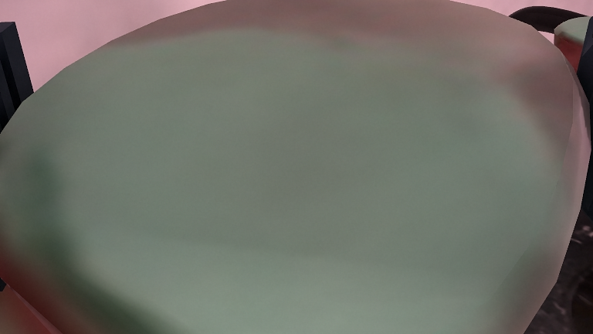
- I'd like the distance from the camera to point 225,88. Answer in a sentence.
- Point 225,88 lies at roughly 2.6 inches from the camera.
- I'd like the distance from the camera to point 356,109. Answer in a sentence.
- Point 356,109 lies at roughly 2.5 inches from the camera.
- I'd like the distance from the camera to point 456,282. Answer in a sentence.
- Point 456,282 lies at roughly 1.7 inches from the camera.
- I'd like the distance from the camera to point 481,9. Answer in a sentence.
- Point 481,9 lies at roughly 3.2 inches from the camera.
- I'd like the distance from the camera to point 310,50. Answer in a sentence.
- Point 310,50 lies at roughly 2.9 inches from the camera.
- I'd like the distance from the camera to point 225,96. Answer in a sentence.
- Point 225,96 lies at roughly 2.6 inches from the camera.
